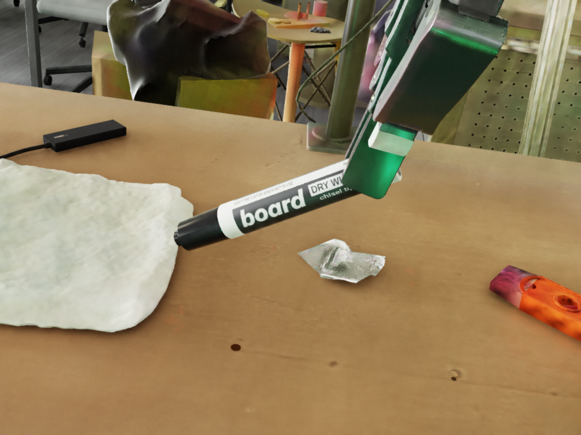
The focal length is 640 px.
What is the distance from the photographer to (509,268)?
578 mm

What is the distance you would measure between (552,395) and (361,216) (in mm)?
258

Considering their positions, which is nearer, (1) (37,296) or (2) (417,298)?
(1) (37,296)

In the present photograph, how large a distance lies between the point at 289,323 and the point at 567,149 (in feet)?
3.77

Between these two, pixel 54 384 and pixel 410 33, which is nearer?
pixel 410 33

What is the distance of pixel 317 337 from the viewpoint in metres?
0.48

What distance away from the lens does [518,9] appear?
1315mm

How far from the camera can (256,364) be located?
1.476ft

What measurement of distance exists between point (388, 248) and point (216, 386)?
0.24 meters

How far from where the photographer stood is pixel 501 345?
1.654 feet

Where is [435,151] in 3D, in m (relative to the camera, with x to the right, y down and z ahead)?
(0.185, -0.084, 0.825)

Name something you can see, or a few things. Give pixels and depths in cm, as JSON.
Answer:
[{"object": "whiteboard marker", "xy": [237, 223], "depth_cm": 31.8}, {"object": "white towel", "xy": [80, 259], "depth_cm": 51.2}, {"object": "crumpled foil", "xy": [334, 257], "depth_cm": 56.9}]

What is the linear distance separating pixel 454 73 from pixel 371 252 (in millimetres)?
387

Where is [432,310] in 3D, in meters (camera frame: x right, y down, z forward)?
(0.117, 0.077, 0.531)

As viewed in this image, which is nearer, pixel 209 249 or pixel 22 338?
pixel 22 338

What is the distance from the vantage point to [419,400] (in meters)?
0.44

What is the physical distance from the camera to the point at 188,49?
3.581 feet

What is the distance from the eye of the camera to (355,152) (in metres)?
0.28
